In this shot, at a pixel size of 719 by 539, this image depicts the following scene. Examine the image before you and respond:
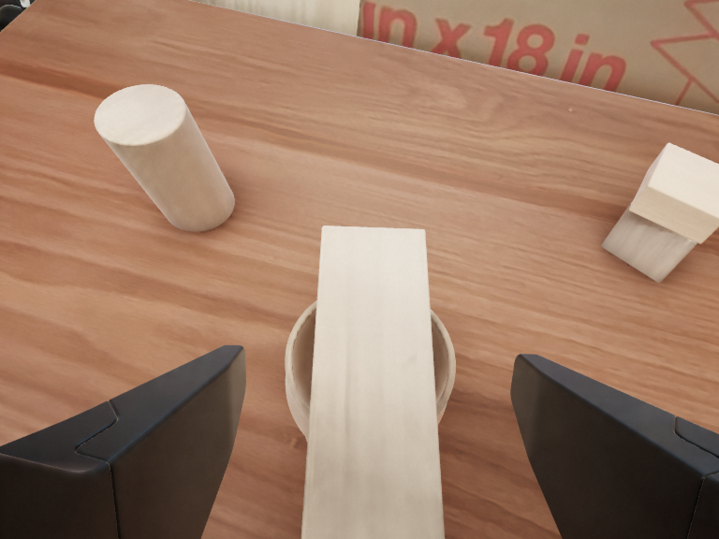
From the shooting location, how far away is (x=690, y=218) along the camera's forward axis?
0.20 metres

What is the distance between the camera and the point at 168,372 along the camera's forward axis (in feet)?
0.29

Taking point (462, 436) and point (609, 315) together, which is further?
point (609, 315)

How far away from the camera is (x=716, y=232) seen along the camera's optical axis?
0.25 metres

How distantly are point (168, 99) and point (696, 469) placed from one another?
0.617 ft

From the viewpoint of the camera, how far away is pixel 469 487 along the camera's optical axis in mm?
181

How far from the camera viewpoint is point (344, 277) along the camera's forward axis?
0.14m

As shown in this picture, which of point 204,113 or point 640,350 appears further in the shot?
point 204,113

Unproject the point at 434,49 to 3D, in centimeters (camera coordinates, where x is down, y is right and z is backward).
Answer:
(-13.6, 4.6, -32.7)

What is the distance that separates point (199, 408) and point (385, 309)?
6.3 cm

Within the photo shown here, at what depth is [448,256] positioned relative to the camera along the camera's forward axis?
9.15 inches

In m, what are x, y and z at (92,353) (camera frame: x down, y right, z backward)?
(0.032, -0.102, -0.201)

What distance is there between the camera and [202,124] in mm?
270

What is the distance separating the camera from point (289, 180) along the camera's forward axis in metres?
0.25

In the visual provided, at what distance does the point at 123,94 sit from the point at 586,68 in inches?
10.02

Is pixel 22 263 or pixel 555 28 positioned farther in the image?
pixel 555 28

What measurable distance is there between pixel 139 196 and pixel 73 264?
42mm
